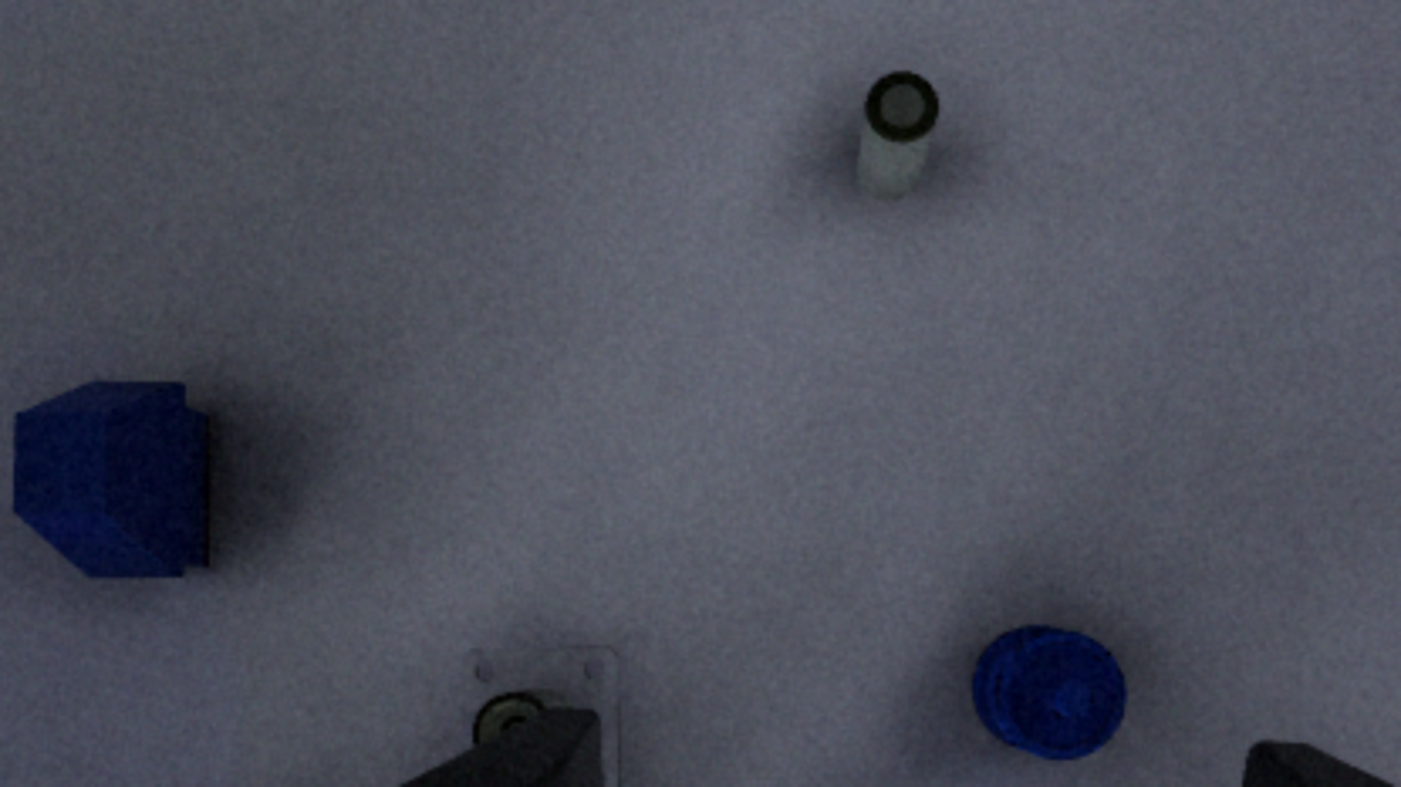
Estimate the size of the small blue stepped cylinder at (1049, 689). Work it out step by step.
Actual size ≈ 1.3 cm
Opposite edges: (1029, 753), (1069, 632)
Apparent size = √((1069 − 1029)² + (753 − 632)²) = 127 px
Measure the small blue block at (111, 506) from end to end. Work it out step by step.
Actual size ≈ 2.1 cm
Opposite edges: (111, 382), (111, 577)
Apparent size = 577 − 382 = 195 px
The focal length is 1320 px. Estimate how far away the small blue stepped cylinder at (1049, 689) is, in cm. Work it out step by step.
Distance from the camera = focal length × actual size ÷ apparent size = 1320 × 1.3 ÷ 127 = 13.5 cm
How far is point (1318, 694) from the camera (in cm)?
15.1
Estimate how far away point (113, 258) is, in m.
0.157
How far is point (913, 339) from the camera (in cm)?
15.5
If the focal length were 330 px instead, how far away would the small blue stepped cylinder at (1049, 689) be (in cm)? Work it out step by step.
Distance from the camera = focal length × actual size ÷ apparent size = 330 × 1.3 ÷ 127 = 3.4 cm
